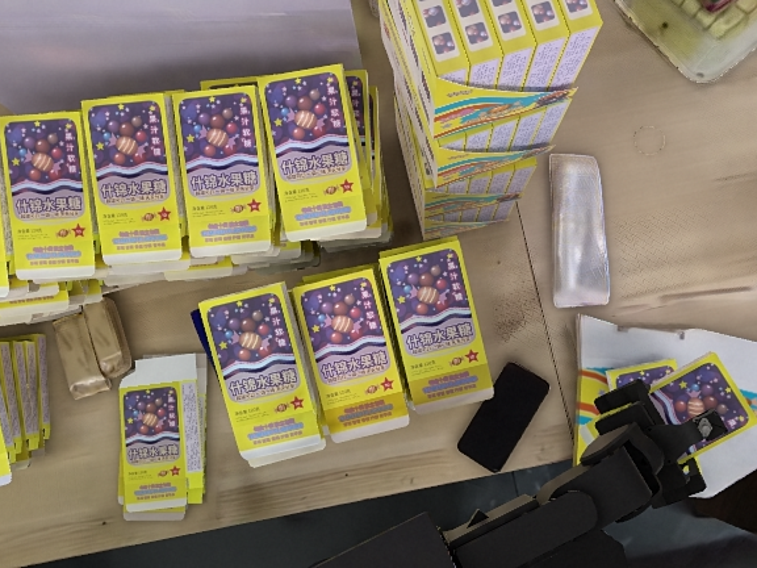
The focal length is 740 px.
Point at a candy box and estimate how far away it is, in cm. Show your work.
Pixel: (176, 456)
Edges: (156, 357), (165, 508)
Size in the image = sqrt((165 - 156)^2 + (508 - 357)^2) = 151 px
Physical size ≈ 23.4 cm
Depth = focal length * physical size / size in the image = 740 * 23.4 / 151 = 114.7 cm
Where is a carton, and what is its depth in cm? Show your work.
Pixel: (423, 291)
Edges: (418, 250), (456, 406)
Size in the image = sqrt((456 - 418)^2 + (406 - 250)^2) = 161 px
Physical size ≈ 19.1 cm
Depth = focal length * physical size / size in the image = 740 * 19.1 / 161 = 87.8 cm
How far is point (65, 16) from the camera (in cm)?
92.0
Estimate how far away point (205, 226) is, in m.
0.877
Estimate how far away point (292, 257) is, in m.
1.010
